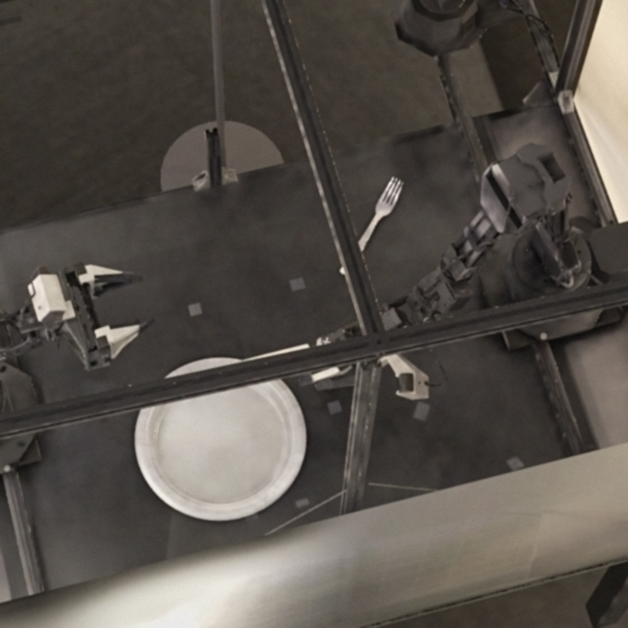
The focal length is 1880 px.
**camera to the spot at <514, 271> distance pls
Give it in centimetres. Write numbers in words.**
two hundred ninety-one centimetres

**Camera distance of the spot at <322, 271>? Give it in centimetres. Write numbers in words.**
three hundred two centimetres

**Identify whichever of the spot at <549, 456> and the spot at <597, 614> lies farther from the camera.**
the spot at <597, 614>

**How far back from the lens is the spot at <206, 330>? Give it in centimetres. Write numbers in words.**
two hundred ninety-seven centimetres

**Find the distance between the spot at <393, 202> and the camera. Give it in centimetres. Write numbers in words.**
three hundred six centimetres

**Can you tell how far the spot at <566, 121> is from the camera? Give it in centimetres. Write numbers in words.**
three hundred eleven centimetres

